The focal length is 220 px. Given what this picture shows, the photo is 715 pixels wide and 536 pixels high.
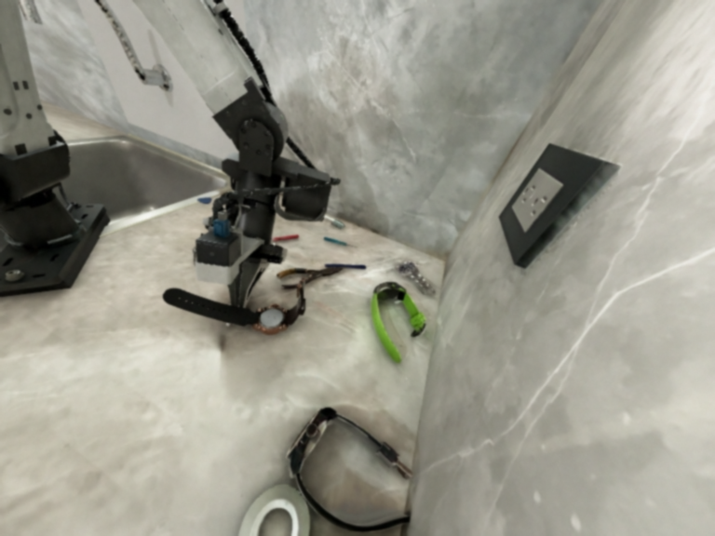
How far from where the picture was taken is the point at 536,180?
8.07 inches

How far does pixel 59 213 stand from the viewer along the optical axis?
0.301 metres

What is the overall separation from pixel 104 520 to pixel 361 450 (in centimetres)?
20.9

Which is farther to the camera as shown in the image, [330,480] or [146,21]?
[146,21]

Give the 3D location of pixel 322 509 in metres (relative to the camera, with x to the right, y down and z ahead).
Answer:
(-0.028, 0.193, 0.173)

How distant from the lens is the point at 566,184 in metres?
0.156

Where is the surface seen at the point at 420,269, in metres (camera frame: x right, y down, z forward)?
(0.140, 0.003, 0.484)

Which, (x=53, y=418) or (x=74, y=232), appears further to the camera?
(x=74, y=232)

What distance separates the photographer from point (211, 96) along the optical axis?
217 millimetres

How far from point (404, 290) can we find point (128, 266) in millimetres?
443

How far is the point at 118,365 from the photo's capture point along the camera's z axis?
0.243 m

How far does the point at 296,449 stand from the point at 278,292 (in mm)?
223

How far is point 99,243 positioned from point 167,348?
0.863 ft

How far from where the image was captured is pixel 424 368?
0.312 meters

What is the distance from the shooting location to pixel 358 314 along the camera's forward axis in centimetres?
36.0

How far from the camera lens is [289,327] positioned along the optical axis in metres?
0.318

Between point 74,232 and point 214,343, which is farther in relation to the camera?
point 74,232
